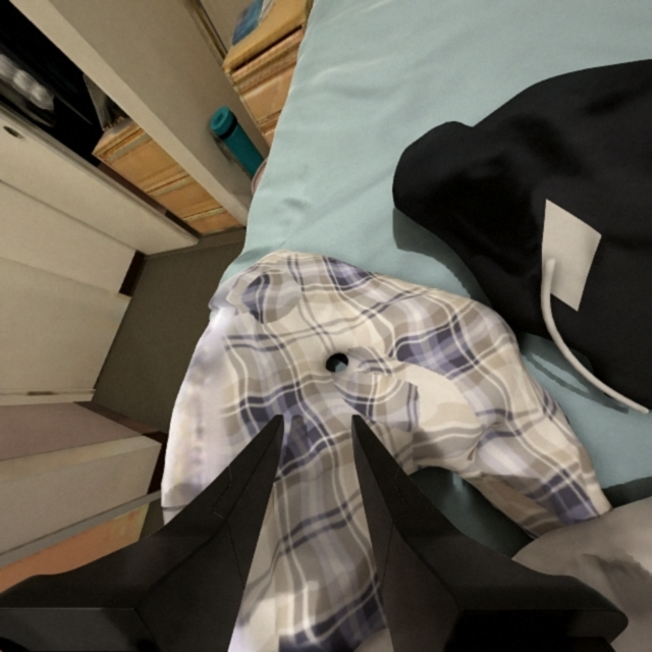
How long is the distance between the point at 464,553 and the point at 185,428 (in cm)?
12.1

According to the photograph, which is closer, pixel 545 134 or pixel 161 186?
pixel 545 134

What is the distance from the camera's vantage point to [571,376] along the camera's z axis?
12.9 cm

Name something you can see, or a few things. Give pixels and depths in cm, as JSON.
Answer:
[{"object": "dresser", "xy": [219, 216], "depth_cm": 157.3}]

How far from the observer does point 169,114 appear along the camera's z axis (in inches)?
35.85

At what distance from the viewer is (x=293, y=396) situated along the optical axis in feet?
0.419

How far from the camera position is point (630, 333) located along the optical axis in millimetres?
92

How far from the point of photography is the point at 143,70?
818 mm

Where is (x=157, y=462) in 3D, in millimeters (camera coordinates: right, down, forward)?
(-1013, 817, 1186)

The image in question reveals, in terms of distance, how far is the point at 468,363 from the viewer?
0.112 m

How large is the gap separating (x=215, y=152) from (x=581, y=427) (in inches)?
64.89

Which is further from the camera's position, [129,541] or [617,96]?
[129,541]

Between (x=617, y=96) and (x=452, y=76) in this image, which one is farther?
(x=452, y=76)

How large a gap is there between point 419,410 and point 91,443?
1.753 metres

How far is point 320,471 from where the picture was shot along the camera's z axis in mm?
120

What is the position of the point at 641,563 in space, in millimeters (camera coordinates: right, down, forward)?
(112, 84, 70)

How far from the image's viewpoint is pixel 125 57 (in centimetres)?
76.9

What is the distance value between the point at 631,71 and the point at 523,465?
20.7 centimetres
